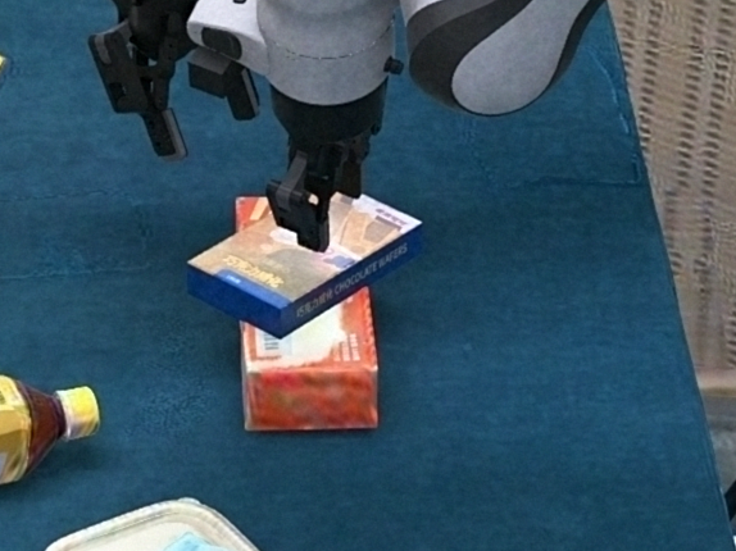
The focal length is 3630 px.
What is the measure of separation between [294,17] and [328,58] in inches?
1.50

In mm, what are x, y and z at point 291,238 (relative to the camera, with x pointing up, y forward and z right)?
(26, 2558, -54)

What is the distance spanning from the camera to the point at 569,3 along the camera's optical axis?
2162mm

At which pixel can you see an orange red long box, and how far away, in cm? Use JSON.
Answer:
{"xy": [286, 394], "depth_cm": 247.5}

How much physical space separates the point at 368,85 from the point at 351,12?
7.6 cm

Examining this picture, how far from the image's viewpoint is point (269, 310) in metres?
2.491

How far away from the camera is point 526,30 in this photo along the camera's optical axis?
216.5 cm

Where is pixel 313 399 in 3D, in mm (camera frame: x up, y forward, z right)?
(-85, 2478, -37)

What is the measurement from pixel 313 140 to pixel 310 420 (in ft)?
0.765

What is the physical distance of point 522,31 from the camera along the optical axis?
2165 millimetres

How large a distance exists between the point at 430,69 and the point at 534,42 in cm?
6.6

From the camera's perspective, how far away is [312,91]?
229.9 cm

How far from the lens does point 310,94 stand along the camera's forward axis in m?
2.301

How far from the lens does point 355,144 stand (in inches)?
95.48

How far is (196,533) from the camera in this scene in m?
2.299
